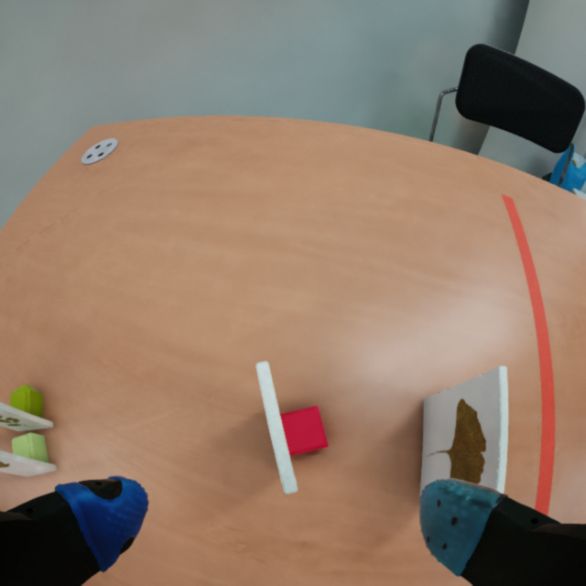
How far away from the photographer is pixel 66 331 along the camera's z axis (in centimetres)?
25.8

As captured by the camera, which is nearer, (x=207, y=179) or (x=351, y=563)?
(x=351, y=563)

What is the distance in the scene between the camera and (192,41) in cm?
52.7

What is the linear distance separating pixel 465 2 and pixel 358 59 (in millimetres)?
576

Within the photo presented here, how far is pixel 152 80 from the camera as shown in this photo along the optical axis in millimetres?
562

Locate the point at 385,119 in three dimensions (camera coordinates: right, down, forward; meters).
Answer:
(0.363, -0.684, 1.019)

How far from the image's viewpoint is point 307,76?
0.749 metres

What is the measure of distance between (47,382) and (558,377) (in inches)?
20.86

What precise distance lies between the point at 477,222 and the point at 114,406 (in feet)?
1.459

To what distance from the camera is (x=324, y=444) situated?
0.191 m

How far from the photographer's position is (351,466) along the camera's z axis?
20.0 centimetres

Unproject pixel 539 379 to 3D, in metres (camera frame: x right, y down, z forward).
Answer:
(0.245, 0.086, 0.222)

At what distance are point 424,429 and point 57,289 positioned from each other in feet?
1.346

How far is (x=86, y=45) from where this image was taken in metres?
0.399

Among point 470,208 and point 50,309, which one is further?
point 470,208

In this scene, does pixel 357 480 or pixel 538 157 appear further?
pixel 538 157

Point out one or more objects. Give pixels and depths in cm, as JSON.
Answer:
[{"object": "white leaf card", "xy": [28, 460], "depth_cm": 15.6}]

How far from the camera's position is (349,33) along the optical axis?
0.662 metres
